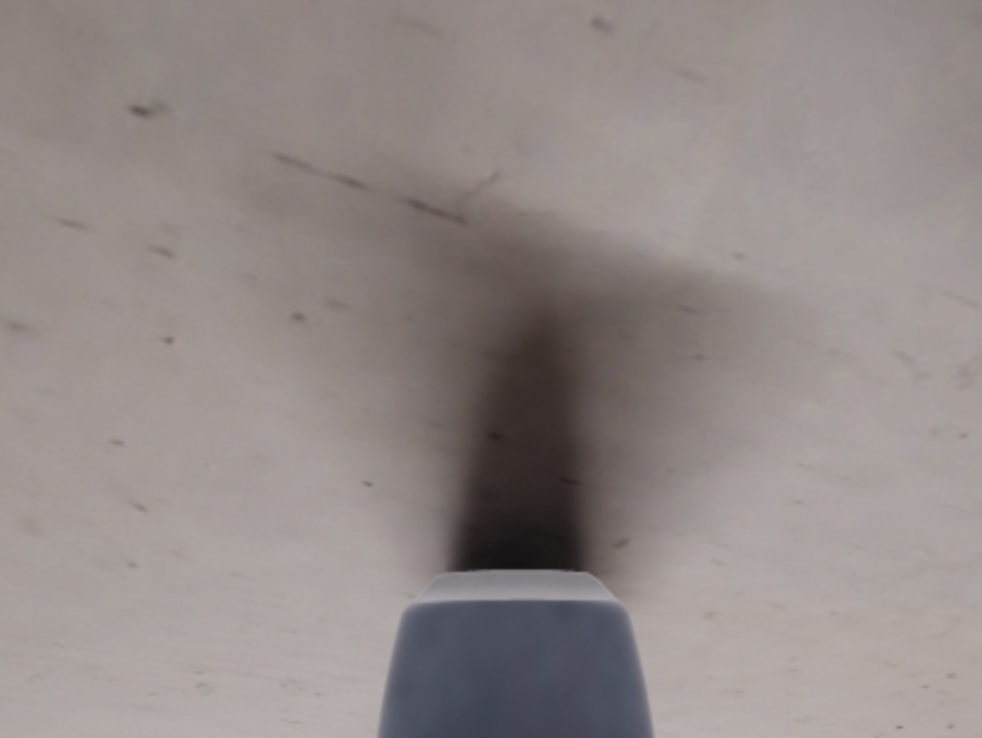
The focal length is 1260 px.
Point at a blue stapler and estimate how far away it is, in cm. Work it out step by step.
Position in the image: (496, 703)
Opposite edges: (377, 721), (652, 721)
Span in pixels = 652 - 377 = 275 px
Real span ~ 2.5 cm
Distance from the camera = focal length * real span / span in pixels = 1260 * 2.5 / 275 = 11.5 cm
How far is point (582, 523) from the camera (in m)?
0.151
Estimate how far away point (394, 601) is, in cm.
16.8
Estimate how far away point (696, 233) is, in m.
0.109
